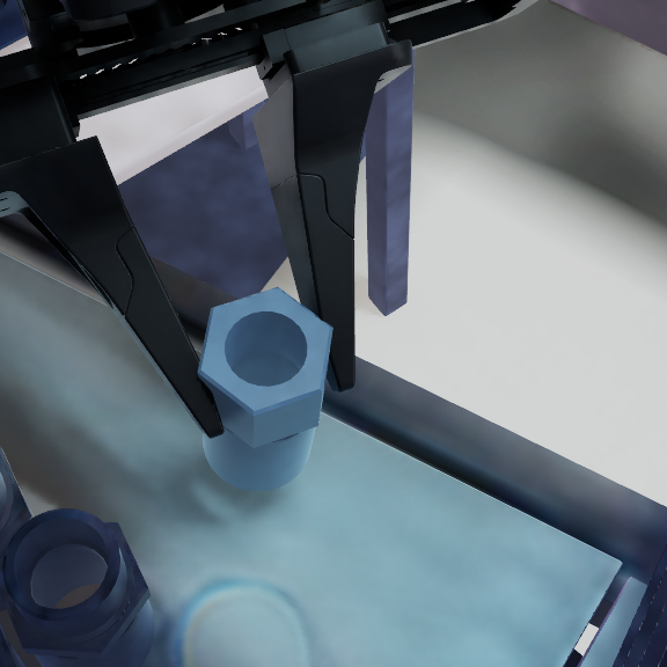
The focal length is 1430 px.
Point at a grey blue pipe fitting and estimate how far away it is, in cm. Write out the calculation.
Position in the image: (273, 432)
Edge pixels: (200, 379), (322, 398)
Size in the image = √((322 − 200)² + (398 − 379)²) = 123 px
Physical size ≈ 2.8 cm
Depth = focal length × physical size ÷ size in the image = 1430 × 2.8 ÷ 123 = 32.6 cm
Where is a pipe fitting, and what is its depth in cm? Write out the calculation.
Position in the image: (104, 558)
Edge pixels: (11, 622), (139, 569)
Size in the image = √((139 − 11)² + (622 − 569)²) = 139 px
Physical size ≈ 3.1 cm
Depth = focal length × physical size ÷ size in the image = 1430 × 3.1 ÷ 139 = 31.9 cm
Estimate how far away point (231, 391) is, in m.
0.315
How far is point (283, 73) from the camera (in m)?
0.325
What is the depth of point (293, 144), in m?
0.314
